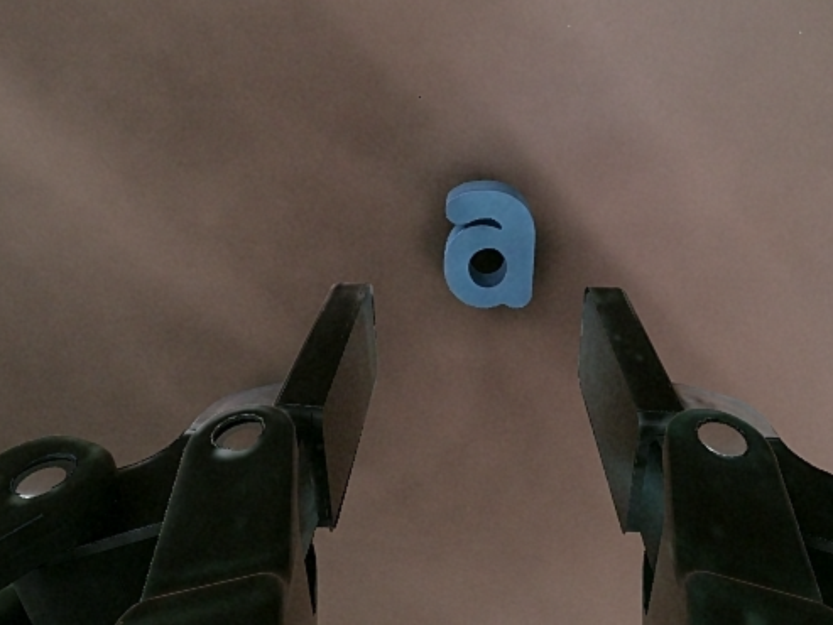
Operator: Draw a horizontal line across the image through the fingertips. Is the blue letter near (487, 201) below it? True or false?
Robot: False.
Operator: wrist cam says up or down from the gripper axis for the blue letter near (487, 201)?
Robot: I'd say up.
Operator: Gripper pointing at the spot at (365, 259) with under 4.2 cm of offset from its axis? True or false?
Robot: True.
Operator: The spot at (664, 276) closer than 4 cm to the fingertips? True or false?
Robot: False.
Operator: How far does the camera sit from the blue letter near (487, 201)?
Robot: The blue letter near (487, 201) sits about 13.4 cm away.
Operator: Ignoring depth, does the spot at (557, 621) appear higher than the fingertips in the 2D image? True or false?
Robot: False.
